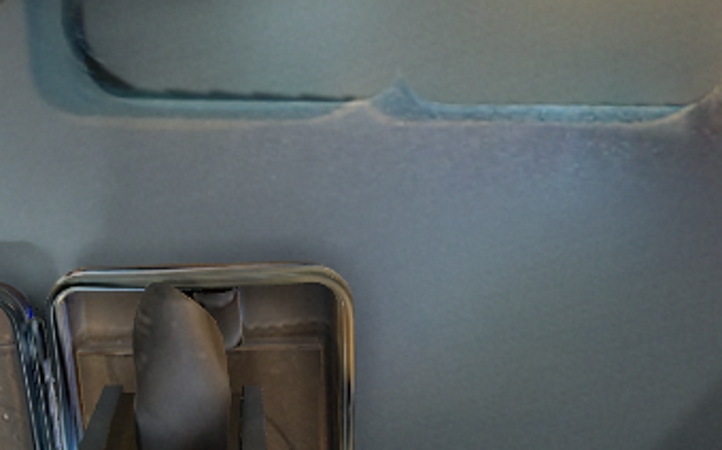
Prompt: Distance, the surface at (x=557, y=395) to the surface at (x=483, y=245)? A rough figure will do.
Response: 5 cm

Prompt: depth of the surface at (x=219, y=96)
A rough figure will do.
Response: 13 cm

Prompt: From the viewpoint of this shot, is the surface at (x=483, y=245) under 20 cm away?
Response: yes

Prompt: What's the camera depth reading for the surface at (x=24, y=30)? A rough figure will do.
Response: 11 cm

